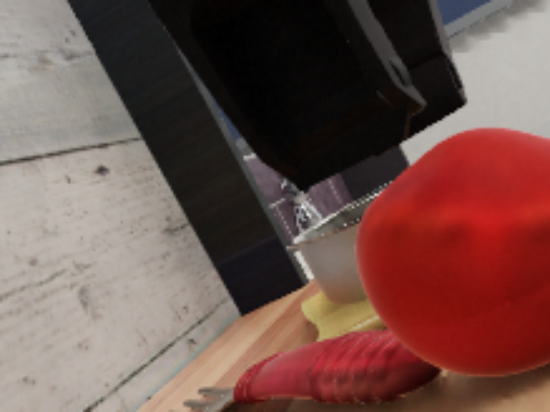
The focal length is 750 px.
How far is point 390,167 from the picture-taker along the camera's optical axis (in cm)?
90.9

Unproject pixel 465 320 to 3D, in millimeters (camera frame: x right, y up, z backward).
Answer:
(35, -21, -136)

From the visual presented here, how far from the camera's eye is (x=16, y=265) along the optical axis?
32.1 centimetres

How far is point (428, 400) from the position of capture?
162mm

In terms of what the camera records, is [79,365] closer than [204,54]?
No

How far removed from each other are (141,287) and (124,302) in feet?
0.063

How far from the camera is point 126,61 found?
0.454 metres

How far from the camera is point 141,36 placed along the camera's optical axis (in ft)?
1.470

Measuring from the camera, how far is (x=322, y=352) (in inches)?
7.44

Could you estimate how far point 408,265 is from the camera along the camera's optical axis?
13.9cm

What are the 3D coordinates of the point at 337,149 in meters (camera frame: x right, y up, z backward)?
(0.010, 0.009, -0.120)

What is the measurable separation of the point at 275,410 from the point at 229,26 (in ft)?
0.441

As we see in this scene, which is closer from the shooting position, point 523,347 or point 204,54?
point 204,54

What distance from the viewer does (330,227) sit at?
335 mm

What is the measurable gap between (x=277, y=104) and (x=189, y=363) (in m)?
0.291

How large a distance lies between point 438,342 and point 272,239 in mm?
306

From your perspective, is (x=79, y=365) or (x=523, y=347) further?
(x=79, y=365)
